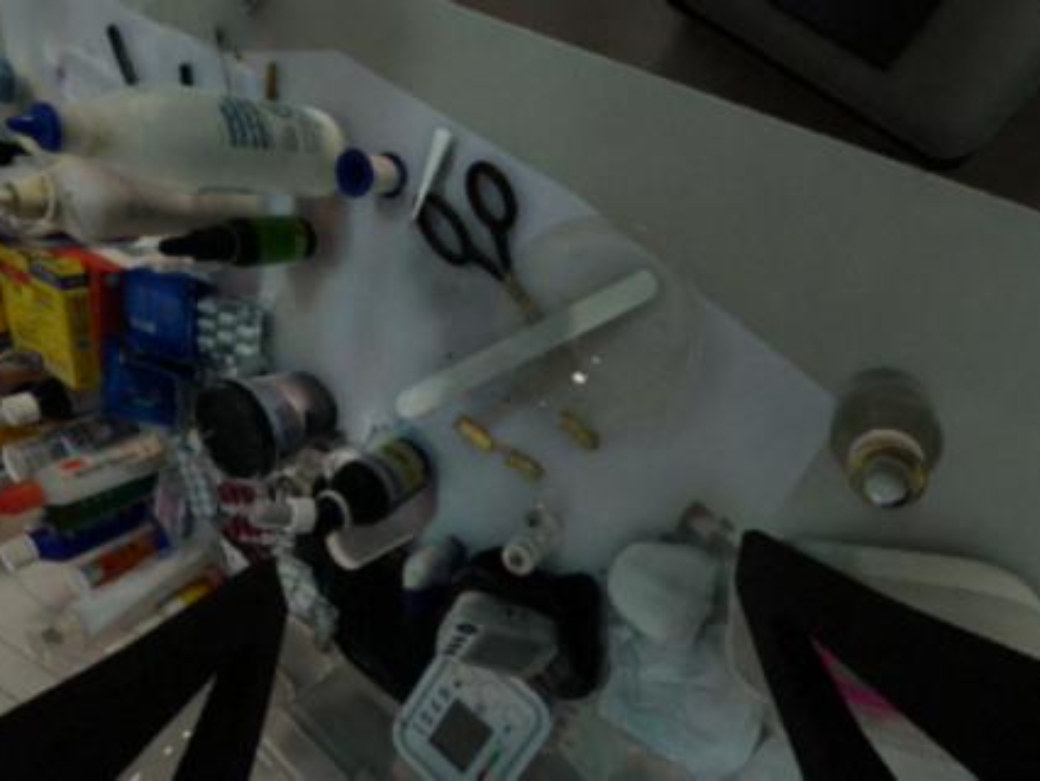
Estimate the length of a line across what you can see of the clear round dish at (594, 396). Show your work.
Actual size ≈ 11.7 cm
Opposite edges: (601, 214), (601, 431)
Size in pixels = 431 - 214 = 217 px
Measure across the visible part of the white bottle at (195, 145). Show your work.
Actual size ≈ 5.9 cm
Opposite edges: (187, 194), (205, 89)
Size in pixels = sqrt((205 - 187)^2 + (194 - 89)^2) = 107 px
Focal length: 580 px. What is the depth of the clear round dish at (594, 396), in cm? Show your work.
Distance from the camera = focal length * actual size / size in pixels = 580 * 11.7 / 217 = 31.3 cm
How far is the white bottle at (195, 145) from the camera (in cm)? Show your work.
Distance from the camera = focal length * actual size / size in pixels = 580 * 5.9 / 107 = 32.0 cm
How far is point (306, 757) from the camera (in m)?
0.49
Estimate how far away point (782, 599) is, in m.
0.10
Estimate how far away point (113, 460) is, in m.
0.59
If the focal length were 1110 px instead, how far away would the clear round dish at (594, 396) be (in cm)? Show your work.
Distance from the camera = focal length * actual size / size in pixels = 1110 * 11.7 / 217 = 59.8 cm
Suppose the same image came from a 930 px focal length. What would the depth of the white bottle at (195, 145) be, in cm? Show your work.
Distance from the camera = focal length * actual size / size in pixels = 930 * 5.9 / 107 = 51.3 cm
